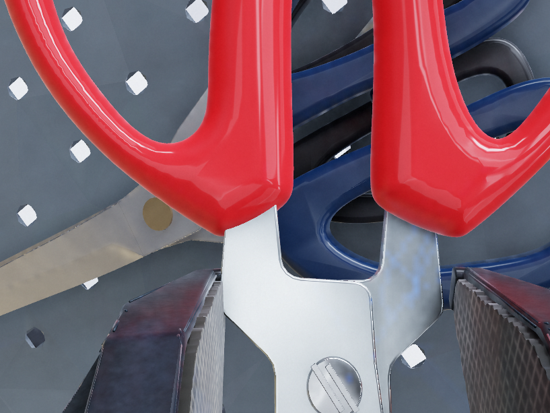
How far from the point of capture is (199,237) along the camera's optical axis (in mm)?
179

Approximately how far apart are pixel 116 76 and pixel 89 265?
0.055 metres

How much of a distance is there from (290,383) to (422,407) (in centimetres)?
11.5

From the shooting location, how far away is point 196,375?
0.232 ft

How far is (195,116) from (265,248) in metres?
0.079

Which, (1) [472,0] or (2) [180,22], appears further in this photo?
(2) [180,22]

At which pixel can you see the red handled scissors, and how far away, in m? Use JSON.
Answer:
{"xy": [244, 128], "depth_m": 0.100}

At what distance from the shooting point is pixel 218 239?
0.178m

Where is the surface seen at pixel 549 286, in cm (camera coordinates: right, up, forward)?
(5.4, -1.6, 16.0)

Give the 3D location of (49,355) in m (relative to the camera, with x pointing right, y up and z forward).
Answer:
(-0.064, -0.042, 0.228)

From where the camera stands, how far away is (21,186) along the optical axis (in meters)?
0.223

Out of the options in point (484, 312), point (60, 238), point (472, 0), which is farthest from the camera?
point (60, 238)

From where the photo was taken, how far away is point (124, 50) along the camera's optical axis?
21.0cm

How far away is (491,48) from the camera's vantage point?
16.8 cm

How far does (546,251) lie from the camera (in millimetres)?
159

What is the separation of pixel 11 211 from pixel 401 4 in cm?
15.4

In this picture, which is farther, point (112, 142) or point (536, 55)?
point (536, 55)

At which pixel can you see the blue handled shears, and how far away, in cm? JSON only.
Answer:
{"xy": [125, 230], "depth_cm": 18.0}

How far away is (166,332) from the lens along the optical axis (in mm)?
73
